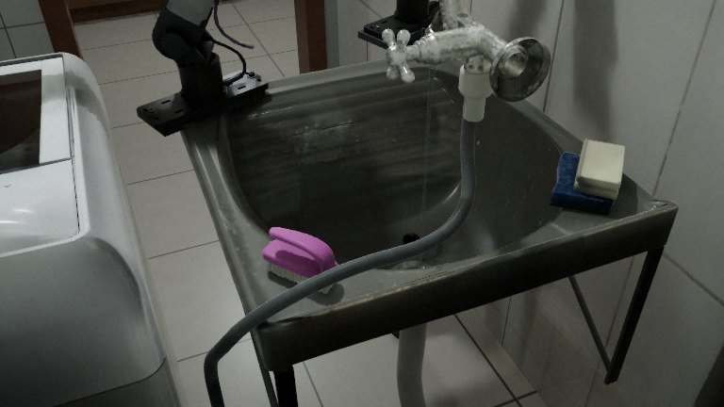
In the depth comparison of the tap handle and the pink scrub brush, the closer one is the tap handle.
The soap bar sits 779 mm from the camera.
The breadth of the soap bar is about 50 mm.
